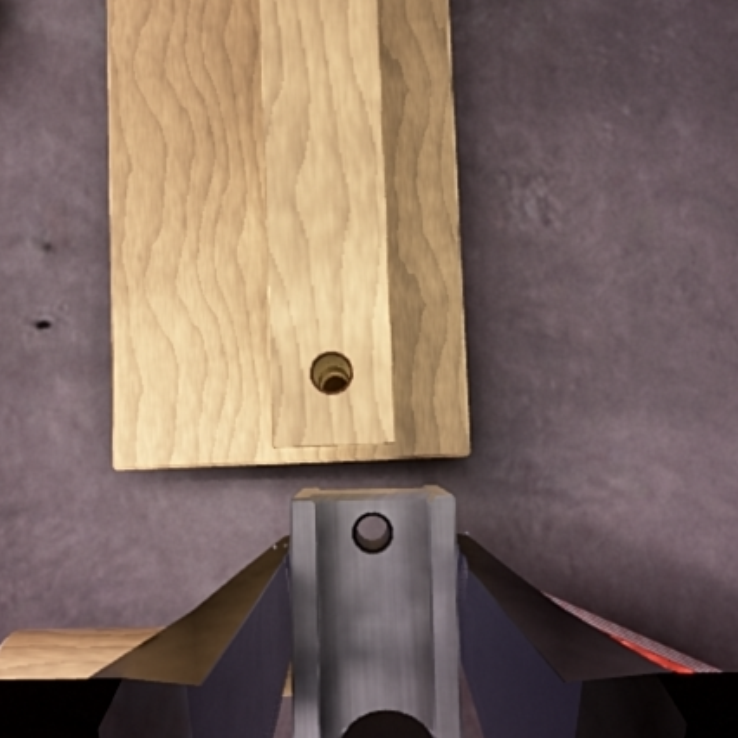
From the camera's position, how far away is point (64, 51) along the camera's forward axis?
0.198m

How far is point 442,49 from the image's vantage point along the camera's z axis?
0.606 ft

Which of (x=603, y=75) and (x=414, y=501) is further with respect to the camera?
(x=603, y=75)

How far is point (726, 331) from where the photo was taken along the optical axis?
19.6 cm

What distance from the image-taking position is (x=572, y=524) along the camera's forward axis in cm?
18.9

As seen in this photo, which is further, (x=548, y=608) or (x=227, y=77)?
(x=227, y=77)

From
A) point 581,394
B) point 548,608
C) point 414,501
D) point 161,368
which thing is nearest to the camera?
point 548,608

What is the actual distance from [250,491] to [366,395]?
90 millimetres

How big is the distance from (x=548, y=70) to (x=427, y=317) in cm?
9.5

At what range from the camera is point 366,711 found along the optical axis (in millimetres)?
122

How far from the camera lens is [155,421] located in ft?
0.562

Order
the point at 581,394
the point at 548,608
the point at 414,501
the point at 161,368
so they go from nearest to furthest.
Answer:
the point at 548,608 → the point at 414,501 → the point at 161,368 → the point at 581,394

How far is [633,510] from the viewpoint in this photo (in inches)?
7.48

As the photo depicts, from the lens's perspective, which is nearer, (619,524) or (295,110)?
(295,110)

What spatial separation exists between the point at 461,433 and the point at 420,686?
0.071 m

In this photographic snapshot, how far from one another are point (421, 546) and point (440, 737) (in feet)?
0.116

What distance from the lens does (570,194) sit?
19.9cm

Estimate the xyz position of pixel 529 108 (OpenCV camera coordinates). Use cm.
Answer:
(5.1, -8.3, 20.1)

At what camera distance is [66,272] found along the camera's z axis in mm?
191

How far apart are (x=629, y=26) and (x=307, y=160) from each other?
0.496ft

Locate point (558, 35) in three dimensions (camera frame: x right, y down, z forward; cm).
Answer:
(6.1, -10.7, 20.4)

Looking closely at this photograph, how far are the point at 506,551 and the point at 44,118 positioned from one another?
0.197m

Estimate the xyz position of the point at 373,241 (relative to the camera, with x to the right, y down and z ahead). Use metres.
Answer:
(0.001, -0.023, 0.113)
